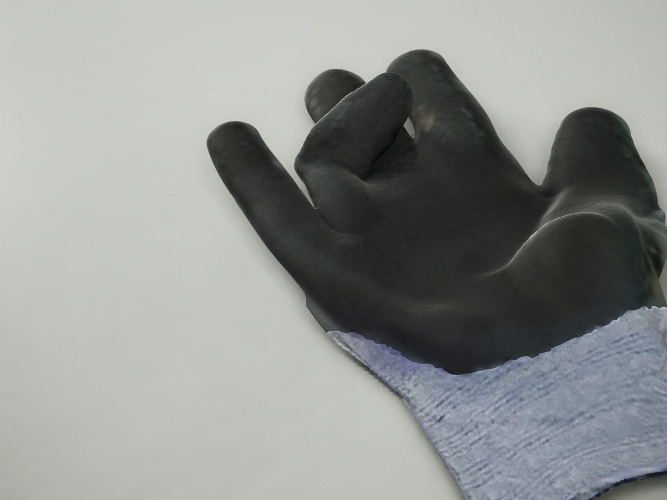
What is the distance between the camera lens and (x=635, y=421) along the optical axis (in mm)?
234

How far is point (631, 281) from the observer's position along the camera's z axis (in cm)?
25.0

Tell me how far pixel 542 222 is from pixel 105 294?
0.411ft

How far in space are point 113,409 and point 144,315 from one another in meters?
0.034

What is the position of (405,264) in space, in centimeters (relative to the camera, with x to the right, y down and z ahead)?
(1.9, 0.4, 28.5)

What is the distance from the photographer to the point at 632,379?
0.778 feet

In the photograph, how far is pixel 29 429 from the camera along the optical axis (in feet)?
0.874

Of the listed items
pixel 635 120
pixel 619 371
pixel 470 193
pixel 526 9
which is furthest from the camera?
pixel 526 9

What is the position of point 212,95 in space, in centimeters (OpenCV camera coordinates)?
(-4.3, -5.6, 38.1)

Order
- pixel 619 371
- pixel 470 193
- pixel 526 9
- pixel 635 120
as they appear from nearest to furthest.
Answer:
pixel 619 371 < pixel 470 193 < pixel 635 120 < pixel 526 9

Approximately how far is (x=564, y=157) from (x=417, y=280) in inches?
2.67

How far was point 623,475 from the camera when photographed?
8.94 inches

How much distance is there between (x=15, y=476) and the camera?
0.838 ft

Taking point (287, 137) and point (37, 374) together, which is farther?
point (287, 137)

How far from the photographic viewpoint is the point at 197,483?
24.9cm

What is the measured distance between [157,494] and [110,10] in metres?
0.254

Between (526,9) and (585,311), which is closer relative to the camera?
(585,311)

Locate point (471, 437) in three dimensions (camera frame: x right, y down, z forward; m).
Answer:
(0.032, 0.043, 0.243)

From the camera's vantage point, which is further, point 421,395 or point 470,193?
point 470,193

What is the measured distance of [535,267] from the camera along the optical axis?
10.49 inches

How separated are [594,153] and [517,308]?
75mm

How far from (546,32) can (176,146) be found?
0.145m

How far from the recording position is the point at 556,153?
318mm
